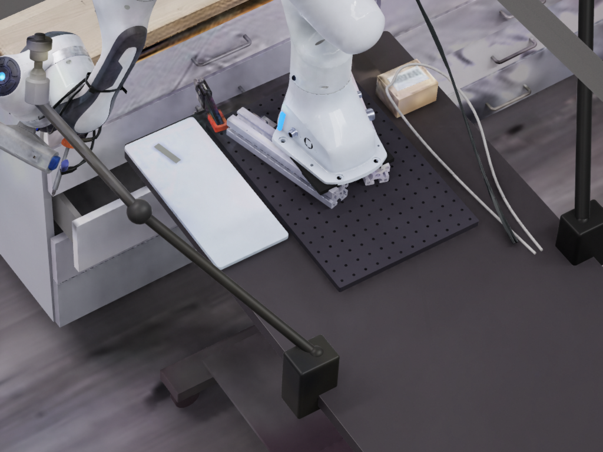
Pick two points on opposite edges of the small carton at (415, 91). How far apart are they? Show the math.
True span ≈ 8.1 cm
Edge pixels: (404, 68), (423, 106)
Apparent span = √((423 - 404)² + (106 - 68)²) = 42 px
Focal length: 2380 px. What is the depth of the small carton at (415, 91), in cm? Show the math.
Distance = focal length · true span / apparent span = 2380 · 8.1 / 42 = 459.0 cm
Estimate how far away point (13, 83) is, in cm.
402.6
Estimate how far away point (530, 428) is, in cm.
405.5
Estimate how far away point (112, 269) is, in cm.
488.0
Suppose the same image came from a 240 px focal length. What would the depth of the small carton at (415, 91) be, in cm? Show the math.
Distance = focal length · true span / apparent span = 240 · 8.1 / 42 = 46.3 cm
